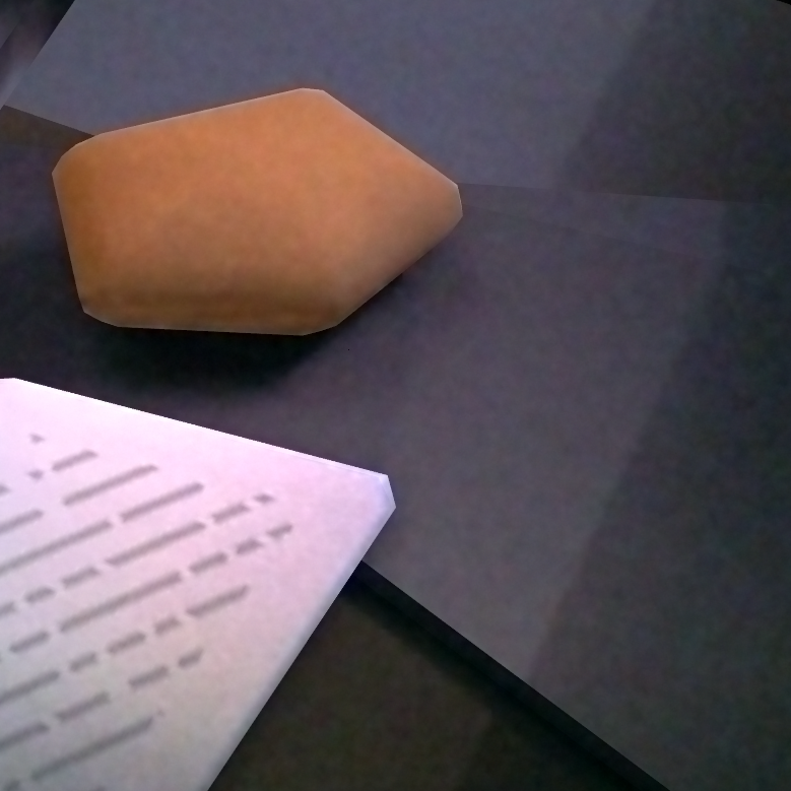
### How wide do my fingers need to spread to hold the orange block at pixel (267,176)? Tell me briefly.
About 3.9 centimeters, judging by the image.

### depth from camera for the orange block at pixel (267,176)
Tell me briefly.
Close to 44.2 centimeters.

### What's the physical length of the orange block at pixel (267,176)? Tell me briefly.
About 6.2 centimeters, I think.

